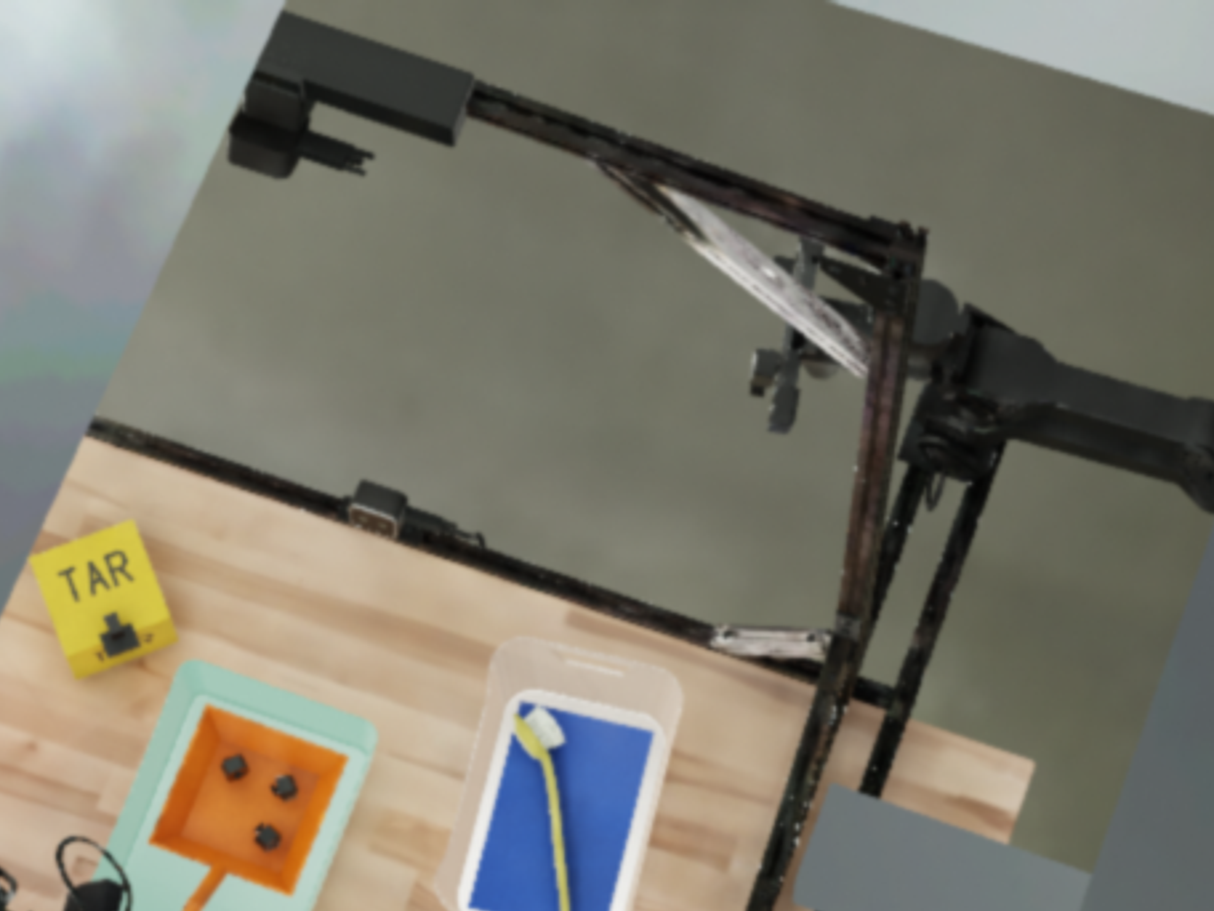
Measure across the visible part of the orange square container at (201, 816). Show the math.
Actual size ≈ 13.2 cm
Edge pixels: (157, 822), (297, 880)
Size in the image = √((297 - 157)² + (880 - 822)²) = 152 px
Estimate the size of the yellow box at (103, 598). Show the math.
Actual size ≈ 11.7 cm
Edge pixels: (81, 538), (127, 660)
Size in the image = √((127 - 81)² + (660 - 538)²) = 130 px
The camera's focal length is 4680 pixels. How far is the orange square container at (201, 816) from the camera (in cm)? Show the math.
Depth = focal length × actual size / size in the image = 4680 × 13.2 / 152 = 406.4 cm
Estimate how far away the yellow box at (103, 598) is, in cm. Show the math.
Depth = focal length × actual size / size in the image = 4680 × 11.7 / 130 = 421.2 cm
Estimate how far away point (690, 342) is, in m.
5.06
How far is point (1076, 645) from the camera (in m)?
4.97
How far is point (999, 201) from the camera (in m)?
5.11
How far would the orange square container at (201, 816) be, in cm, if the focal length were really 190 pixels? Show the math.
Depth = focal length × actual size / size in the image = 190 × 13.2 / 152 = 16.5 cm
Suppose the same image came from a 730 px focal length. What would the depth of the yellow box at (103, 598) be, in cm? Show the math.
Depth = focal length × actual size / size in the image = 730 × 11.7 / 130 = 65.7 cm
